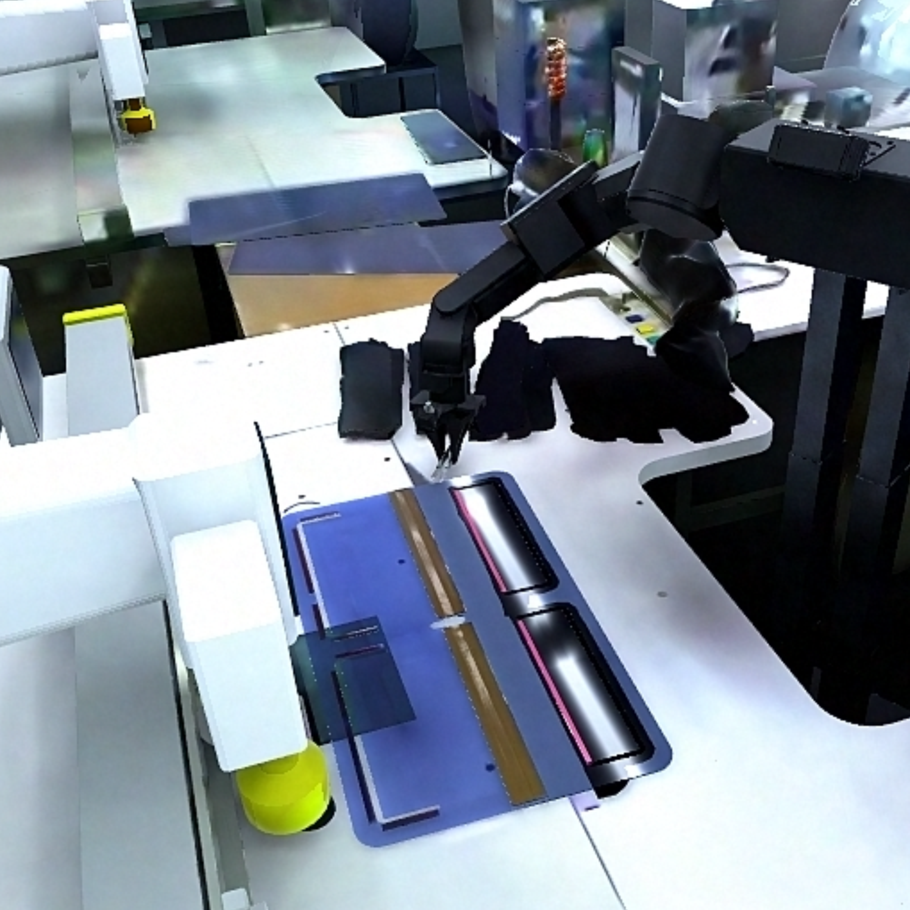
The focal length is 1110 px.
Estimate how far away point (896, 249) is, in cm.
113.0
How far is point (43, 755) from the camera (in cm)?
126.7
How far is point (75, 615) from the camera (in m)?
1.111
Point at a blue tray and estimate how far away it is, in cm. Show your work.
Position in the image: (431, 701)
Endpoints: (317, 684), (595, 615)
Apparent size = sqrt((595 - 317)^2 + (684 - 615)^2) = 286 px
Real size: about 35.5 cm
Distance = focal length * real size / apparent size = 1110 * 35.5 / 286 = 137.8 cm
